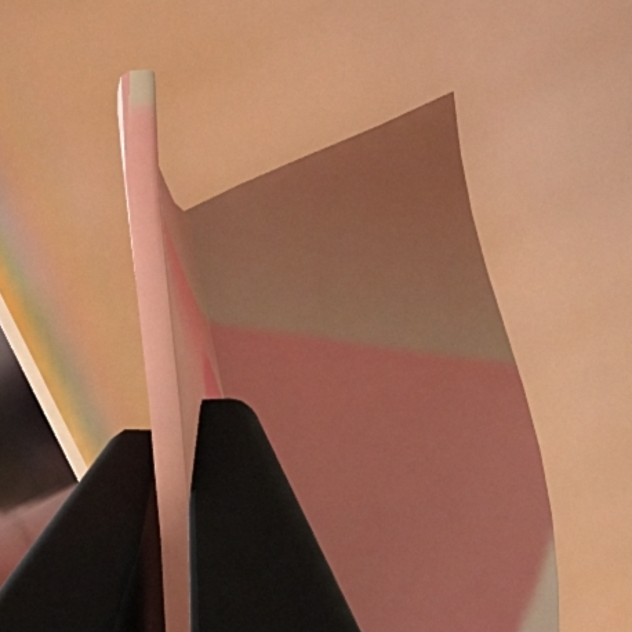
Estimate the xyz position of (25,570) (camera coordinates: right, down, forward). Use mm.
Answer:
(-15, 13, 62)

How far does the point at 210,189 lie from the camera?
5.99 inches

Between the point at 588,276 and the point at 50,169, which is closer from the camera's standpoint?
the point at 50,169

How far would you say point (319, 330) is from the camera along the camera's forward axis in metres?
0.109

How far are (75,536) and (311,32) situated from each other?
102mm

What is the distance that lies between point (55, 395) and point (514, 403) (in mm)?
62

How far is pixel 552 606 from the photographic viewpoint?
0.112m

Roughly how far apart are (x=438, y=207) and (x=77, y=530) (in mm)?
52

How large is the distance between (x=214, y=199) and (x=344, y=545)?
0.033 m

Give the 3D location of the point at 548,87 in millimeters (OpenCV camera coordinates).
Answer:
(32, -31, 169)

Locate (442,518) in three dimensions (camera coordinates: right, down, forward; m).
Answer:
(0.011, 0.018, 0.110)

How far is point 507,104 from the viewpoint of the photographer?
167mm

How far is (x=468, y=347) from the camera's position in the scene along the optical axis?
109 mm

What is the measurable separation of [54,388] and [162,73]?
40mm

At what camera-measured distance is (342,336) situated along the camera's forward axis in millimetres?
109

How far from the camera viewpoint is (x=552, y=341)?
0.173 m

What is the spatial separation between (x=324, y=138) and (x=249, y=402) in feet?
0.189

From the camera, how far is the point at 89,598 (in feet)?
0.193

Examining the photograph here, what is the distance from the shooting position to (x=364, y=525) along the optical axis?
110 millimetres
